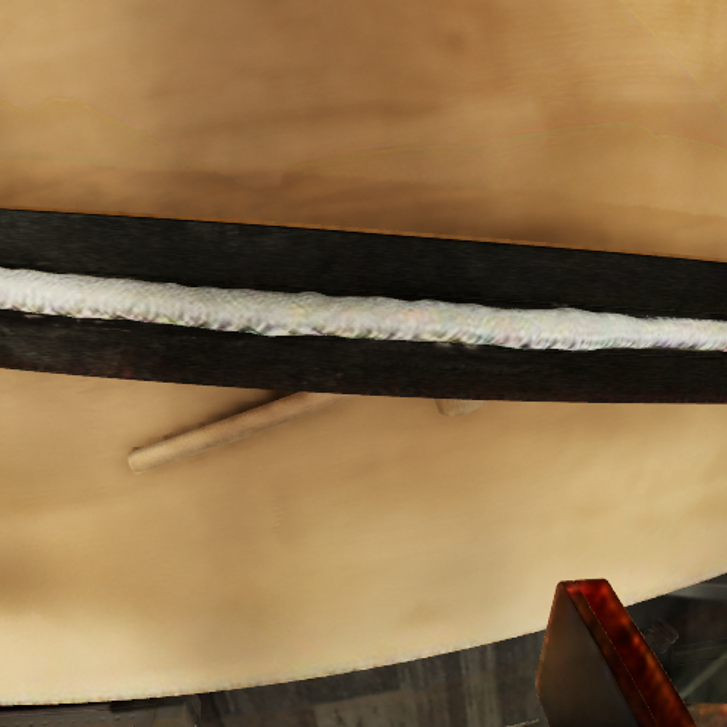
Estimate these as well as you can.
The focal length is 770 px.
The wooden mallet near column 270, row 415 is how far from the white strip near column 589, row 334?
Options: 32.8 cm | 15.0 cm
15.0 cm
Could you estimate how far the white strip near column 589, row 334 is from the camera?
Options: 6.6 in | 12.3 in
12.3 in
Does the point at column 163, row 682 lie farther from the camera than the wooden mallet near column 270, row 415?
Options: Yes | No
Yes
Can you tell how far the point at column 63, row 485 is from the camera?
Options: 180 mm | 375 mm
375 mm
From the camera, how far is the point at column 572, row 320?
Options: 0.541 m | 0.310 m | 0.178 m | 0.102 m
0.310 m
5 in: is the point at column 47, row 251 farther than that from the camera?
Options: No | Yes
Yes
